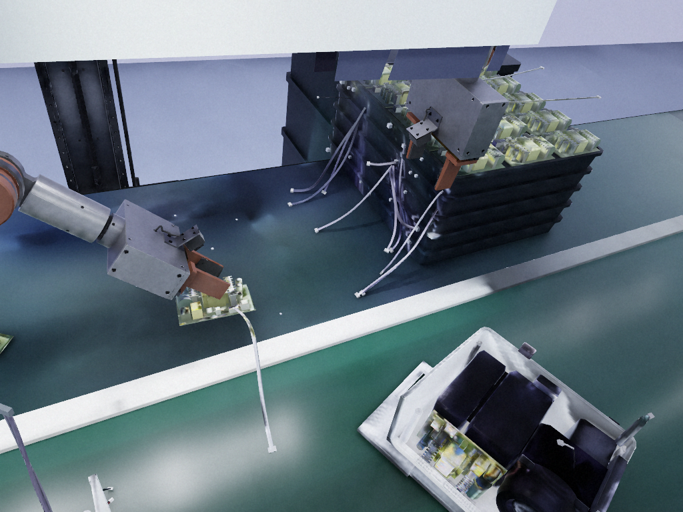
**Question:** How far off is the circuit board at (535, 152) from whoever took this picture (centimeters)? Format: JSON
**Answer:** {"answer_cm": 84.3}

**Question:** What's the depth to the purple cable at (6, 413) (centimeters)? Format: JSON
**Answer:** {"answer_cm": 34.6}

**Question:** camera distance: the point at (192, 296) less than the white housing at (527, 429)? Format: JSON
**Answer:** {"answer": false}

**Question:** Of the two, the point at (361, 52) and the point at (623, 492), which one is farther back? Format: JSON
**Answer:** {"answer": "point at (623, 492)"}

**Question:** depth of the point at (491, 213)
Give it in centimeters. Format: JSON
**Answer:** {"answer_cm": 90.2}

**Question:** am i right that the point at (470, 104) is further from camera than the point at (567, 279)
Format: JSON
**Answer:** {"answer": false}

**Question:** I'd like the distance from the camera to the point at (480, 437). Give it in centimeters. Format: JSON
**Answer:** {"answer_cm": 58.1}

